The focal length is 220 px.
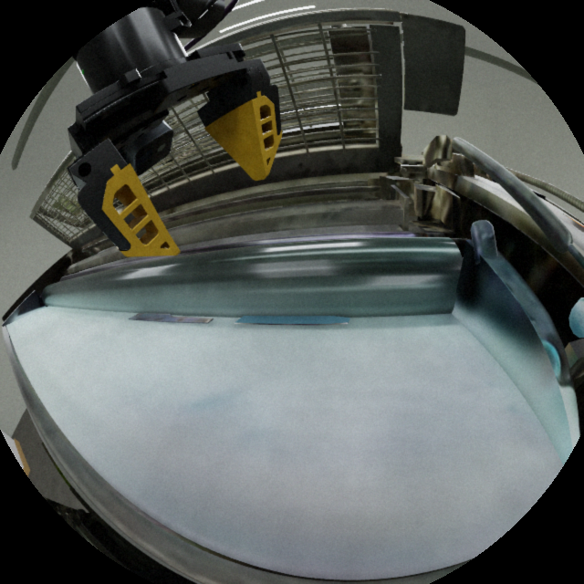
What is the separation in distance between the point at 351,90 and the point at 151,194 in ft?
1.360

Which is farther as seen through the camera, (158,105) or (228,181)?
(228,181)

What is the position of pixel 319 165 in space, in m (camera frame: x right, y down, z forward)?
(0.043, -0.197, 0.307)

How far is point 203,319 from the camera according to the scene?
0.720 feet

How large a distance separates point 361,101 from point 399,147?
97 millimetres

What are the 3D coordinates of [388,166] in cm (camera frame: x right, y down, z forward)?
(15.1, -19.7, 28.8)

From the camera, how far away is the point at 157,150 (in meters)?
0.138

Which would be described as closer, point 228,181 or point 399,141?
point 399,141

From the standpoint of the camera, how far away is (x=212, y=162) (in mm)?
403

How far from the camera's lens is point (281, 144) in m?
0.365

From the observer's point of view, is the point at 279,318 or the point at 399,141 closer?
the point at 279,318

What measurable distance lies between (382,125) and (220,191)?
294mm

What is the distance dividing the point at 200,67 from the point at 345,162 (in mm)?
282

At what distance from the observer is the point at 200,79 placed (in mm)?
64

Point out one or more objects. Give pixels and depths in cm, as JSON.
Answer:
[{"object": "machine guard", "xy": [307, 151], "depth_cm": 28.4}, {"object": "long flat blade", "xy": [146, 318], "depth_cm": 23.9}]

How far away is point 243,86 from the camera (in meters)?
0.088

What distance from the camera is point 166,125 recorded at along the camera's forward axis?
12.4 cm

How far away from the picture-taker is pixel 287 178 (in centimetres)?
33.6
